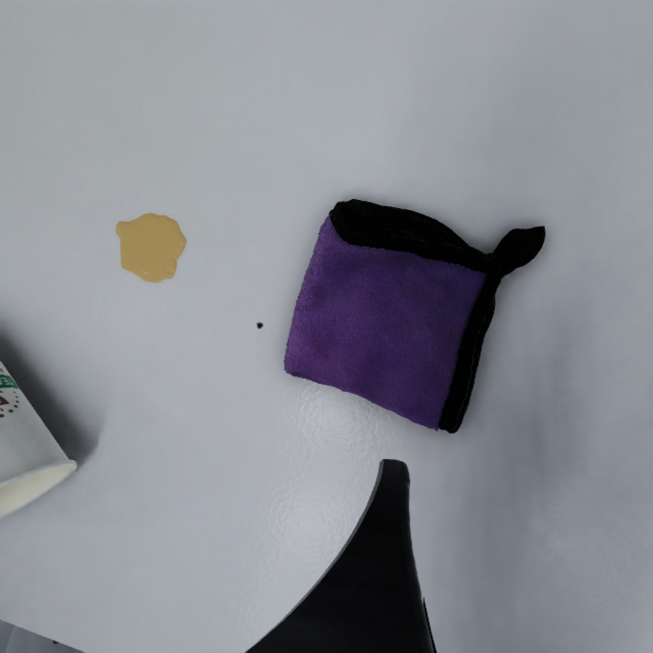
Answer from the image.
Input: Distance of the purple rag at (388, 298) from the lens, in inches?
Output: About 10 in.
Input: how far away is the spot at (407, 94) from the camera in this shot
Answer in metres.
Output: About 0.28 m.
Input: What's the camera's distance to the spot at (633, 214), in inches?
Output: About 11 in.
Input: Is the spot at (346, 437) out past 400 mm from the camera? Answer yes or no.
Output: No.
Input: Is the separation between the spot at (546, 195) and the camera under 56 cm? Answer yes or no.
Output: Yes.
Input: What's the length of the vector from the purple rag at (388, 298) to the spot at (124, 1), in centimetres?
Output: About 26 cm.
